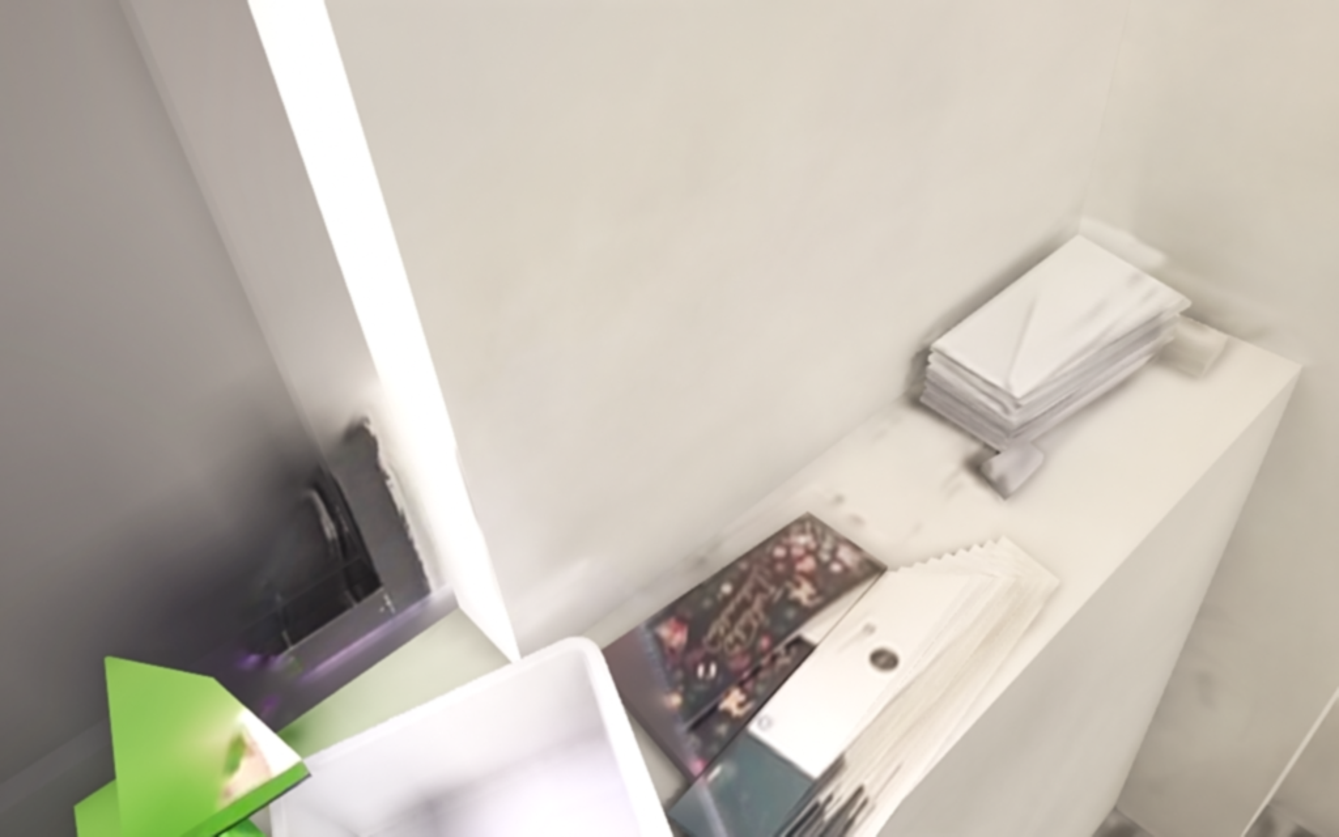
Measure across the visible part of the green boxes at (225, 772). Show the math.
Actual size ≈ 12.1 cm
Edges: (113, 750), (295, 787)
Size in pixels = sqrt((295 - 113)^2 + (787 - 750)^2) = 186 px
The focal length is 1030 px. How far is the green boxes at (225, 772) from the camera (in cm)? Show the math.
Distance from the camera = focal length * actual size / size in pixels = 1030 * 12.1 / 186 = 67.0 cm
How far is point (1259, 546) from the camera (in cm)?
117.9
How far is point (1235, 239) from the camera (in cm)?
101.5
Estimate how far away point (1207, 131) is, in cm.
98.0
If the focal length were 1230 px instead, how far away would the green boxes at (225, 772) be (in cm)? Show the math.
Distance from the camera = focal length * actual size / size in pixels = 1230 * 12.1 / 186 = 80.0 cm
